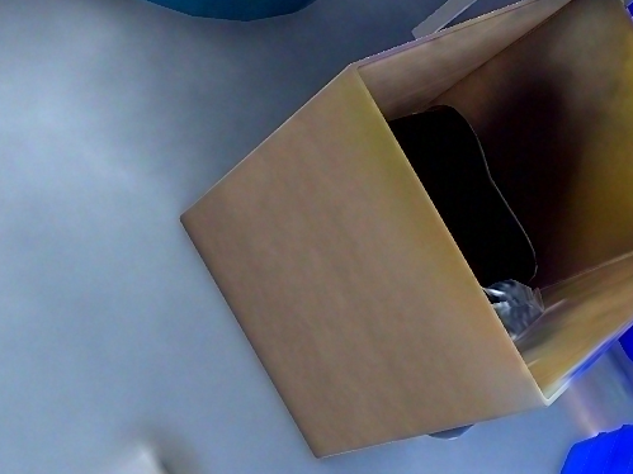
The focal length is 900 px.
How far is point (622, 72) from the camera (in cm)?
105.0
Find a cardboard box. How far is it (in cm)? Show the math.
Pixel: (425, 360)
Edge pixels: (371, 55), (561, 393)
Apparent span = sqrt((561 - 371)**2 + (393 - 55)**2) = 388 px
Actual span ~ 33.3 cm
Distance from the camera = focal length * actual span / apparent span = 900 * 33.3 / 388 = 77.2 cm
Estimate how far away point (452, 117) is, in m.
1.130
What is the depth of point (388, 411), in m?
0.875
